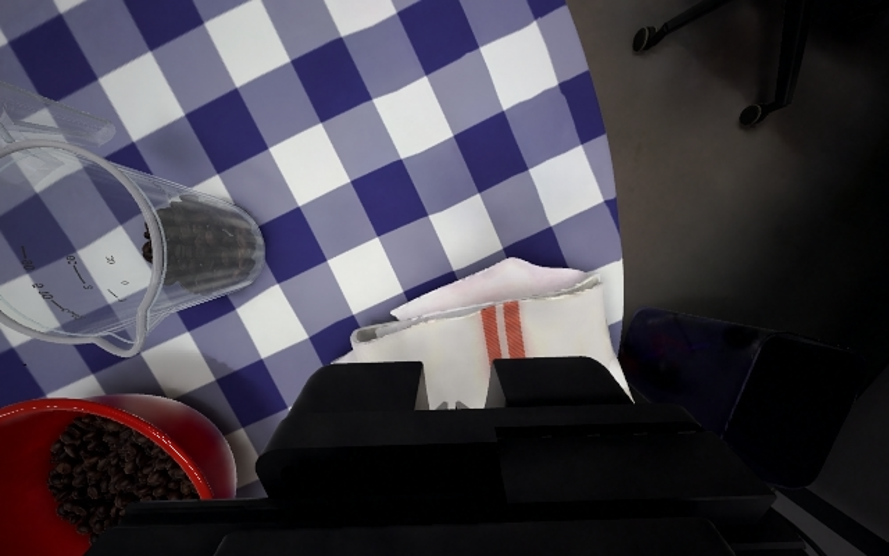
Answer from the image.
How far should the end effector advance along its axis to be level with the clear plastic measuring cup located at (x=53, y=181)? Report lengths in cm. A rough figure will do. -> 3 cm
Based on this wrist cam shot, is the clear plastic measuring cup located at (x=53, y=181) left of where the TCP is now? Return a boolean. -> true
